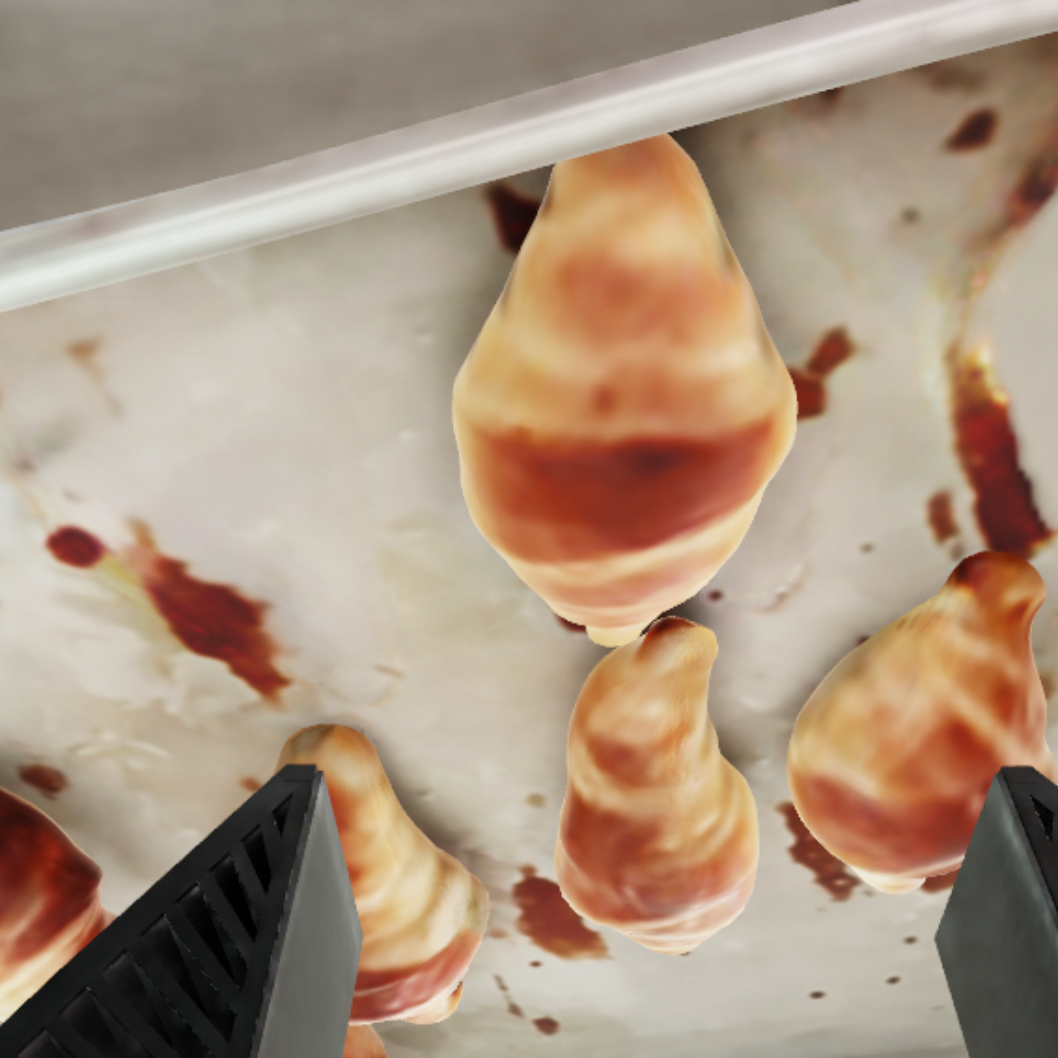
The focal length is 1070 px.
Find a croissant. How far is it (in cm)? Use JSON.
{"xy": [612, 385], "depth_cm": 13.0}
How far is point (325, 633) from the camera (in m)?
0.20
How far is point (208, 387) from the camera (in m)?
0.16
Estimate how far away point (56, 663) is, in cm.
20.1
